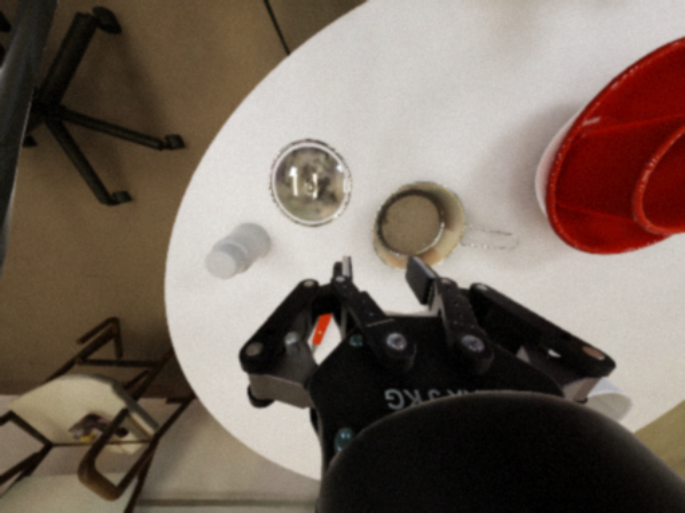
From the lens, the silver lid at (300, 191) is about 21.8 centimetres away.
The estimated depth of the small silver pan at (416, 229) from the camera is 24.2 centimetres.
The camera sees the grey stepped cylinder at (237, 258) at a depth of 18.5 centimetres.
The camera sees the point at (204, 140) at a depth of 83.1 centimetres.
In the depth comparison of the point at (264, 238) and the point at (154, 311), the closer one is the point at (264, 238).
